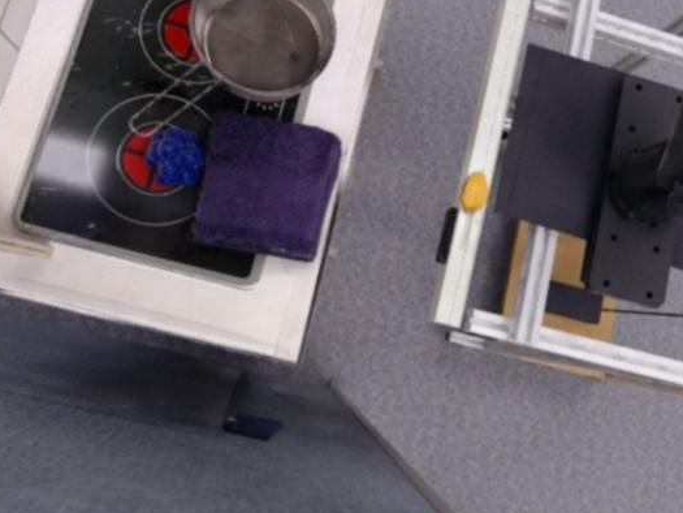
Farther one, point <648, 266> or the blue grape bunch toy at pixel <169, 145>?
point <648, 266>
Which of point <436, 218> and the pan at pixel <289, 18> is at the front, depth-wise?
pan at pixel <289, 18>
Estimate how far from the lens the dark purple cloth at pixel <260, 212> is. In cm, please.
43.7
Say the depth of point <583, 414>. In cm, please.
114.9
How far is point <119, 231> from me, looking through this camera (cm)?
43.4
is point <279, 353> closer than 20 centimeters to the camera
no
Give me the range from the camera to point <178, 495>. In cm, please.
32.8
